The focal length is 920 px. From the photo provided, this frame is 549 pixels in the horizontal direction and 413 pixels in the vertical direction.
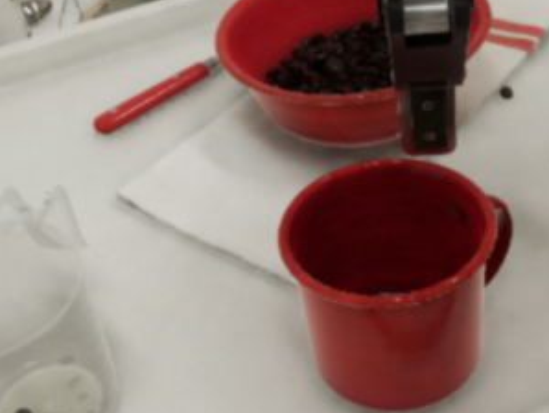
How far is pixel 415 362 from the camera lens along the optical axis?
373mm

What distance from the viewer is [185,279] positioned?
48.8 cm

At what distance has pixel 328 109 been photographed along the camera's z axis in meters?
0.506

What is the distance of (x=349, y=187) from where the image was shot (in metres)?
0.412

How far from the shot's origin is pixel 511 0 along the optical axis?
0.631 m

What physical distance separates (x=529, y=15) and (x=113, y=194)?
299 mm

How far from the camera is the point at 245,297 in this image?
471mm

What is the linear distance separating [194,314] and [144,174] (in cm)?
12.0

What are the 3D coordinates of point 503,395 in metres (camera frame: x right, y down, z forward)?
(0.102, 0.084, 0.399)

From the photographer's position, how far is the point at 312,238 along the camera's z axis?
1.349 ft

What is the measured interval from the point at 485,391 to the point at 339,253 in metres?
0.093

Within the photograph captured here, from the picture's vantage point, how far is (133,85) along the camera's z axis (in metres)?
0.646

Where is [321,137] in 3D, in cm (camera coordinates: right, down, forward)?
(2.7, -4.0, 53.3)
